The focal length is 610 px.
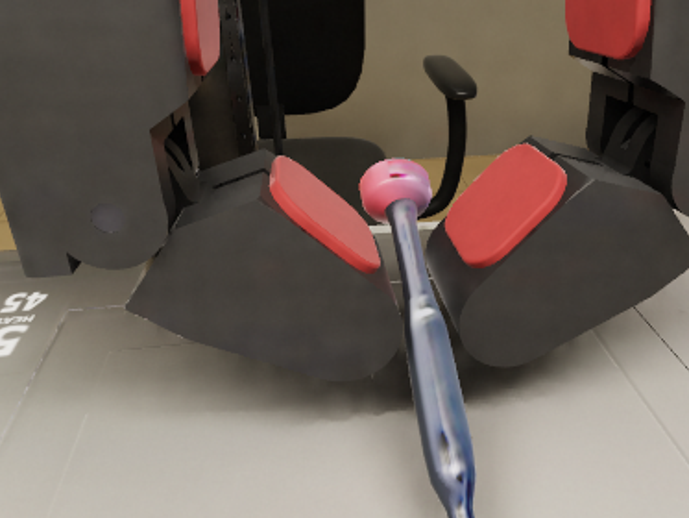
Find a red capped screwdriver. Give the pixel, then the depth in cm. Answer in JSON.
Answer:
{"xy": [440, 428], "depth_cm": 12.6}

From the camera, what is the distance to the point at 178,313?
0.416 ft

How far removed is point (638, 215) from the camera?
0.125 m

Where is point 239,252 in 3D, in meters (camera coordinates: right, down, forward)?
(-0.021, -0.001, 0.122)

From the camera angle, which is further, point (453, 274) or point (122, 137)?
point (453, 274)

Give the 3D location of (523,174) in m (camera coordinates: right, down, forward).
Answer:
(0.042, -0.020, 0.138)

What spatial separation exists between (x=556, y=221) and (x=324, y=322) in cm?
5.4

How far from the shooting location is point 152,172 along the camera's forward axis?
112 mm

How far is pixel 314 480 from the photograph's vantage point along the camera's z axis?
0.148 meters

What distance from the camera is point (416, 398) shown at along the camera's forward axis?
13.3 cm

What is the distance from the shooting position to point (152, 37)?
10.3 cm

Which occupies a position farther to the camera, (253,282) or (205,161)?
(205,161)

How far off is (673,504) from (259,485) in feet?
0.317

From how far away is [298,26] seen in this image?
126.3 centimetres

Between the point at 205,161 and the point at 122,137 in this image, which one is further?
the point at 205,161

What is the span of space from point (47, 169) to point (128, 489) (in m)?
0.080

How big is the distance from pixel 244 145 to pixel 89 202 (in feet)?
1.872

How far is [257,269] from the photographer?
0.124m
